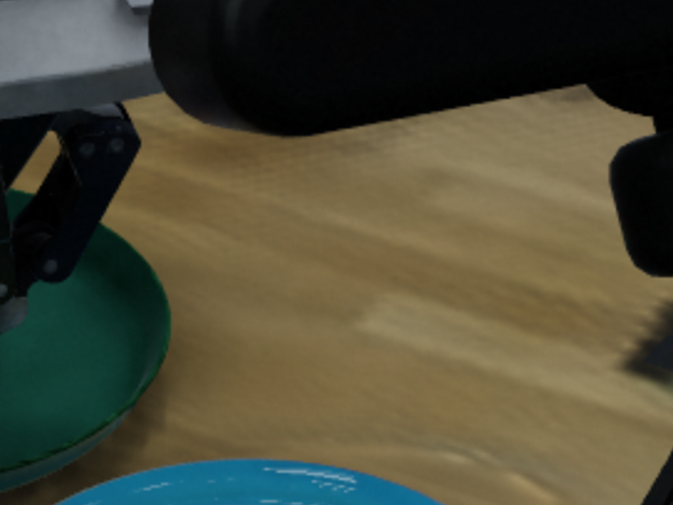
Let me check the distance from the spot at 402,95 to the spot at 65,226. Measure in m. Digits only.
0.83

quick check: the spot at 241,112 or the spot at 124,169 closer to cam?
spot at 241,112

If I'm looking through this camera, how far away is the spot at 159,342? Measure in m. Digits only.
1.69

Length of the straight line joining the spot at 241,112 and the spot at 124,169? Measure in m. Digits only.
0.83

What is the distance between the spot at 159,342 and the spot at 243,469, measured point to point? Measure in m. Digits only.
0.07

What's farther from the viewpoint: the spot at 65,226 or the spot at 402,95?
spot at 65,226

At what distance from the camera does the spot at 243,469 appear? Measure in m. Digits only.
1.63

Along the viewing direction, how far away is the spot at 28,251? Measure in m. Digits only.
1.64

